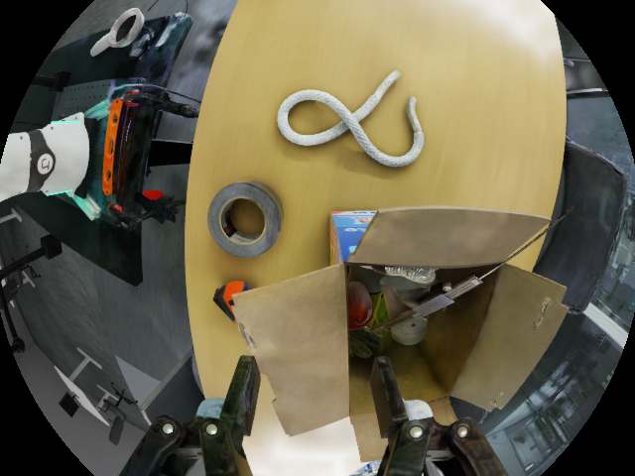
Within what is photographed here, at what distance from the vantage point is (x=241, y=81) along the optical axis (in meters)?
0.312

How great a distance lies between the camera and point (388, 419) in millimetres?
66

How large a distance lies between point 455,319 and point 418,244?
0.672ft

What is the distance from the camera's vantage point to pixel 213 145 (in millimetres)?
347

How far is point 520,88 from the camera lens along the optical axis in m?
0.293

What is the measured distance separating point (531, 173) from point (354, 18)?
1.737 feet

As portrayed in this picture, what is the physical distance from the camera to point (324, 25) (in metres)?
0.278

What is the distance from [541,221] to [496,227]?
0.154 feet

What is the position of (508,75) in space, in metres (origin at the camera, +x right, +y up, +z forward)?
(0.446, 0.379, 0.286)

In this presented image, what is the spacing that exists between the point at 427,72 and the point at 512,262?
1.640 feet

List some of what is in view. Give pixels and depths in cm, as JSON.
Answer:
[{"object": "grey metal caliper", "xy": [431, 300], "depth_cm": 24.3}, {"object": "orange spirit level", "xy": [121, 110], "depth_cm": 25.5}, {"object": "white rope", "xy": [374, 100], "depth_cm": 31.3}]

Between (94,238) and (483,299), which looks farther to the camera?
(94,238)

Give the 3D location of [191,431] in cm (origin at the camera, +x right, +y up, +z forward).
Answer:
(-4.9, -7.5, 5.4)

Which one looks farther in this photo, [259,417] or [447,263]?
[259,417]

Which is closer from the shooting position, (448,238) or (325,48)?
(448,238)

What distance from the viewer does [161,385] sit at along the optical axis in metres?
0.557

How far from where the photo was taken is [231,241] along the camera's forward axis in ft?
1.166

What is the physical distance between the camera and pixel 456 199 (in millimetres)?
383
